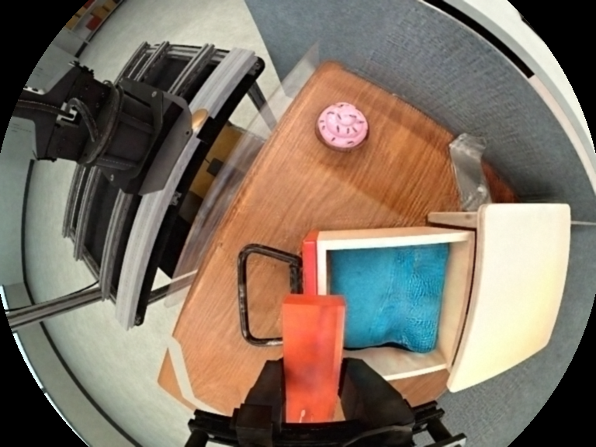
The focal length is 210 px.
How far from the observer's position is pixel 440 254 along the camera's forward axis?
140mm

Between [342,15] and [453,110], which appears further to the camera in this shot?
[453,110]

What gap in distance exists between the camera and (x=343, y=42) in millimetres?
170

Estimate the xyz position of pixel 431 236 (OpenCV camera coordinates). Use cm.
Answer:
(8.5, 0.8, 11.5)

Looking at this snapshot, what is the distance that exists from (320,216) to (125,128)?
23.6 centimetres

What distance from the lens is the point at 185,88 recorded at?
9.58 inches

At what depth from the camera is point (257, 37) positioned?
2.947ft

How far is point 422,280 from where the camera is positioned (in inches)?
5.78

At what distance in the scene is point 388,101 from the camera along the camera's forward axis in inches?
7.78

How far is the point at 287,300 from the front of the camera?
8.9cm

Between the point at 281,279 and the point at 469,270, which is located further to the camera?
the point at 281,279

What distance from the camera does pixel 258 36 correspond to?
0.897 meters

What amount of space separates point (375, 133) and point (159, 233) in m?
0.329

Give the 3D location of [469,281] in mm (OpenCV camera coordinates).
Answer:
(123, 41, 112)

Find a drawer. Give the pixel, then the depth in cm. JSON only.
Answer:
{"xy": [404, 362], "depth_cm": 13.1}

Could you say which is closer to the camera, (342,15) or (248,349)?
(342,15)

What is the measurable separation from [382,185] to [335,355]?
6.69 inches

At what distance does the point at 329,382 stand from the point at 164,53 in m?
0.515
